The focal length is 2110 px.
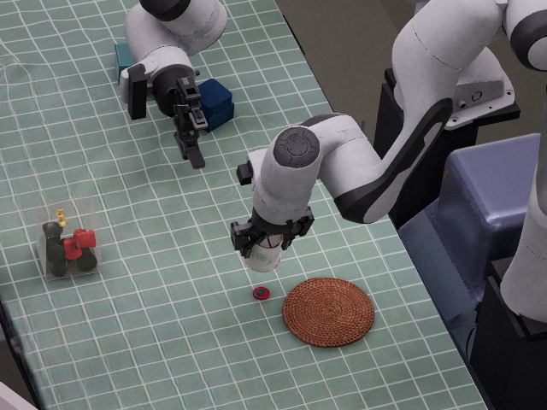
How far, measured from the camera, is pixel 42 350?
3.445 metres

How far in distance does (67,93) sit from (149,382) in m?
0.687

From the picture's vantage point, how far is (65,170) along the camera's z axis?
3727 millimetres

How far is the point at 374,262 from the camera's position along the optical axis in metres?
3.626

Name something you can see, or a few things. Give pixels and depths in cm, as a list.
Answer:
- brown woven round coaster (326, 312): 353.3 cm
- clear box (71, 254): 351.6 cm

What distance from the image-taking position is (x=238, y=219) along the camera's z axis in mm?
3675

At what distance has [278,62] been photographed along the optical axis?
3.955 m

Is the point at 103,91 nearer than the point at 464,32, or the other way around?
the point at 464,32

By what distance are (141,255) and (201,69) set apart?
481 mm

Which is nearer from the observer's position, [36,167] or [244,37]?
[36,167]

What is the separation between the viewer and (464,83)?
150.04 inches

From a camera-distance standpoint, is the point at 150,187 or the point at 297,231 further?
the point at 150,187

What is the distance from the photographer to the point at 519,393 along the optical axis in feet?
12.005

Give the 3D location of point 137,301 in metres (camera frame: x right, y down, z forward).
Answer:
(-0.229, 0.163, 3.530)

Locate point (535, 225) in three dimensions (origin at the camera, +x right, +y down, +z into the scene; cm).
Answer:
(42.5, 3.4, 341.9)

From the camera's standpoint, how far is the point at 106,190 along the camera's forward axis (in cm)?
370.0

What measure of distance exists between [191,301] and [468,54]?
723mm

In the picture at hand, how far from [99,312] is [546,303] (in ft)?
2.444
